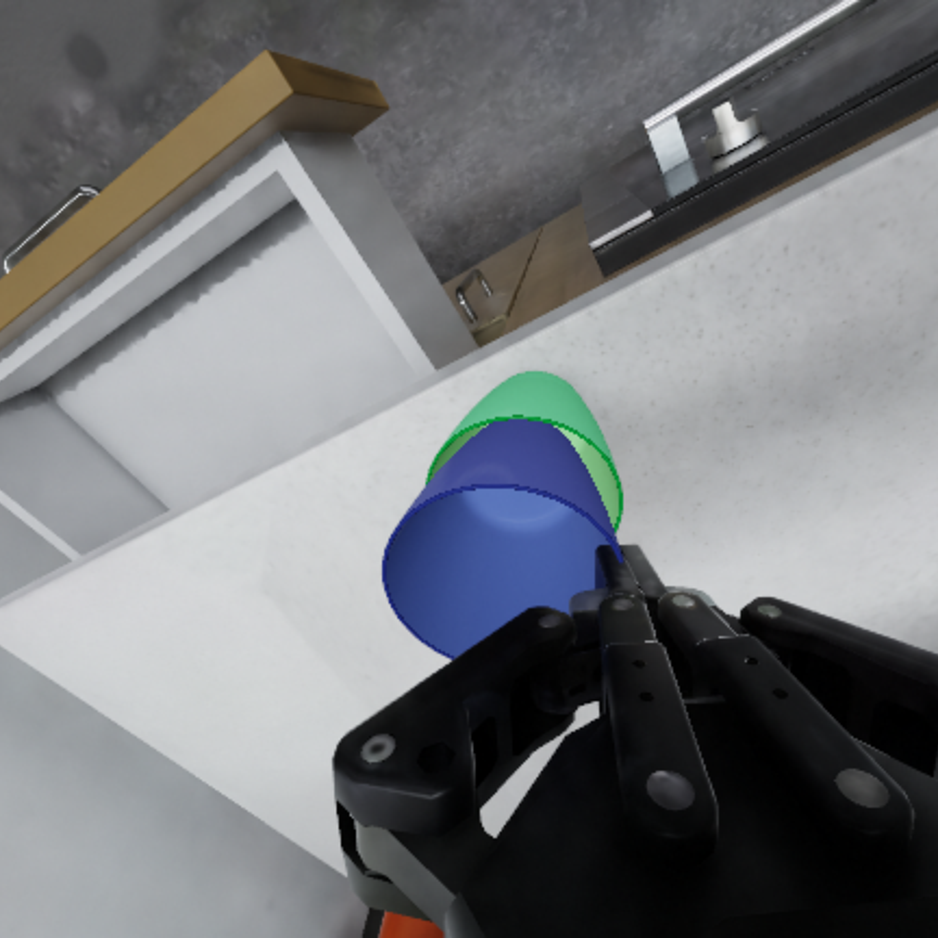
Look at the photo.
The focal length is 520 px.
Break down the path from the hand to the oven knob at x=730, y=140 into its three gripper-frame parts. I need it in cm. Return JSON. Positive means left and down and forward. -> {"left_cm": -11.5, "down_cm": -20.5, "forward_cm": 23.4}
